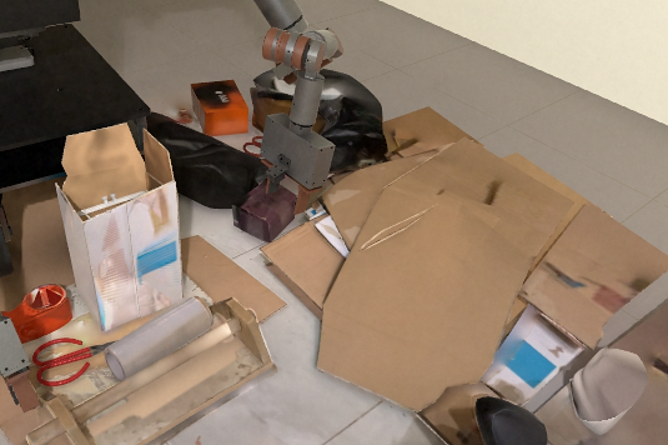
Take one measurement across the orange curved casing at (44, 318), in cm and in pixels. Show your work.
True size ≈ 9.6 cm
Edge pixels: (28, 293), (53, 332)
Apparent size = sqrt((53 - 28)^2 + (332 - 293)^2) = 46 px
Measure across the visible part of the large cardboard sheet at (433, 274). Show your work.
True size ≈ 37.5 cm
Edge pixels: (358, 236), (510, 313)
Apparent size = sqrt((510 - 358)^2 + (313 - 236)^2) = 170 px
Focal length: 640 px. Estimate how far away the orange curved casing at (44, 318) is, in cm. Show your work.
Depth = focal length * true size / apparent size = 640 * 9.6 / 46 = 133.6 cm
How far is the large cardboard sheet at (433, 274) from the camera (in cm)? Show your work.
Depth = focal length * true size / apparent size = 640 * 37.5 / 170 = 141.2 cm
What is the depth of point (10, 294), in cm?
142.0
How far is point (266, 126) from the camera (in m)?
1.200
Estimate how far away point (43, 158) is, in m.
1.330
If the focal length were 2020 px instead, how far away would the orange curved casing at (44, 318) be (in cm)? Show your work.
Depth = focal length * true size / apparent size = 2020 * 9.6 / 46 = 421.6 cm
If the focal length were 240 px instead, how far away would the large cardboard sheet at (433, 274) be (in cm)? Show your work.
Depth = focal length * true size / apparent size = 240 * 37.5 / 170 = 52.9 cm
